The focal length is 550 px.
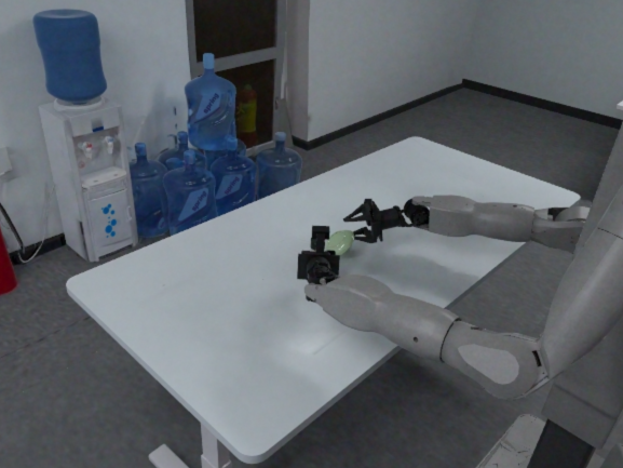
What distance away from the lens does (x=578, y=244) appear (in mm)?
1195

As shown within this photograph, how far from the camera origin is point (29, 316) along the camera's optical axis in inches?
98.47

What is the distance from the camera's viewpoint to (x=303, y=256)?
134.3 cm

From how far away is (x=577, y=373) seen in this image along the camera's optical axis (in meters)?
1.30

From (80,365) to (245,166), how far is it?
1.39 meters

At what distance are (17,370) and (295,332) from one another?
1.49 m

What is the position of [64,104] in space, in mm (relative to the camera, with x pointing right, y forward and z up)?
(-1145, 2553, 600)

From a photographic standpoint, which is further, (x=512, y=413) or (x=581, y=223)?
(x=512, y=413)

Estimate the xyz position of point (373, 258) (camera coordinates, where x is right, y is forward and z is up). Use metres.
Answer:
(0.182, 1.621, -0.073)

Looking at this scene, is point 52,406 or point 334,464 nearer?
point 334,464

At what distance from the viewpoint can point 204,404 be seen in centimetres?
112.7

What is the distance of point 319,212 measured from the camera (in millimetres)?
1840

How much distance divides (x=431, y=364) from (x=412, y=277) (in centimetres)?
97.0

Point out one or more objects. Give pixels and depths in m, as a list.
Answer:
- water cooler (104, 162): 2.781 m
- water jug (205, 95): 2.929 m

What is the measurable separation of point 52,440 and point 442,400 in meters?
1.48

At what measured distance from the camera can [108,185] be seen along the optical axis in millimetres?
2758

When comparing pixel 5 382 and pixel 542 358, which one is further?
pixel 5 382

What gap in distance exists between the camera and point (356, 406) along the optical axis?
2160 millimetres
